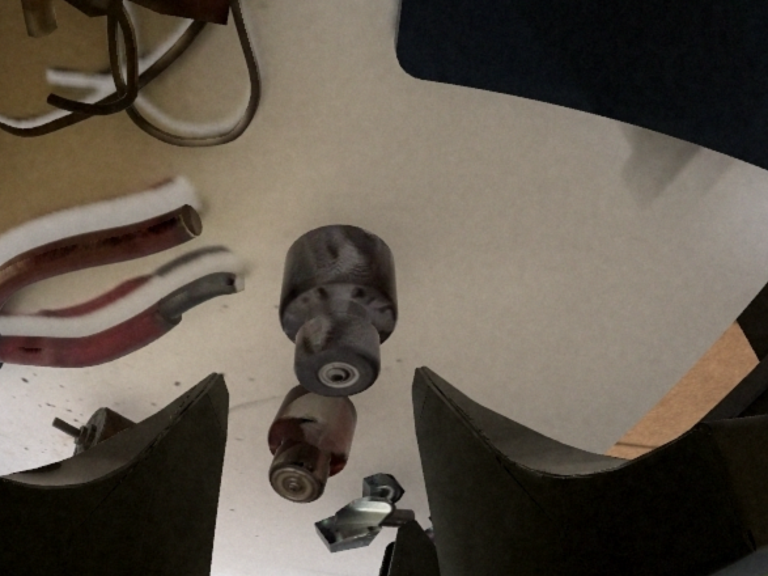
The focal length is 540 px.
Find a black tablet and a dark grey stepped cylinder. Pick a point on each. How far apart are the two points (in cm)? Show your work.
Black tablet: pixel (586, 28), depth ~ 11.2 cm
Dark grey stepped cylinder: pixel (343, 269), depth ~ 15.3 cm
Offset across the image ~ 8.7 cm
Depth offset = 15.3 - 11.2 = 4.1 cm
Straight-line distance = sqrt(offset across the image**2 + depth offset**2) = sqrt(8.7**2 + 4.1**2) = 9.6 cm
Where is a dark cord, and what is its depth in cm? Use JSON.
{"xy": [118, 101], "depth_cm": 12.9}
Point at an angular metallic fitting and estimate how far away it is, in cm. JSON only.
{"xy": [374, 508], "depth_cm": 28.3}
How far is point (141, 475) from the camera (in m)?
0.083
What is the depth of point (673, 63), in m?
0.116
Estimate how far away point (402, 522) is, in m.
0.321
